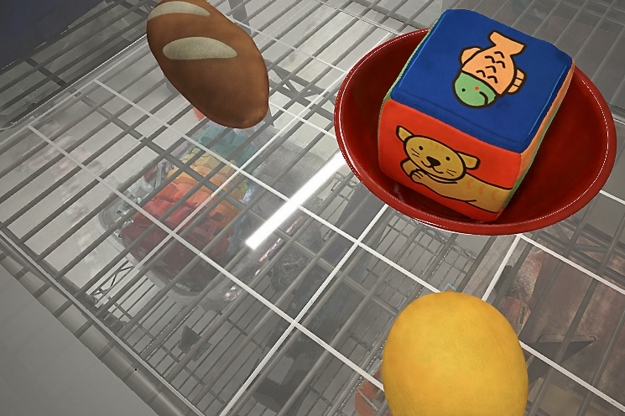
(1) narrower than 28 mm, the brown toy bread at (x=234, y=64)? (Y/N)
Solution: N
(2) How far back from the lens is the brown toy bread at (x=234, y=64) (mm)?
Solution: 315 mm
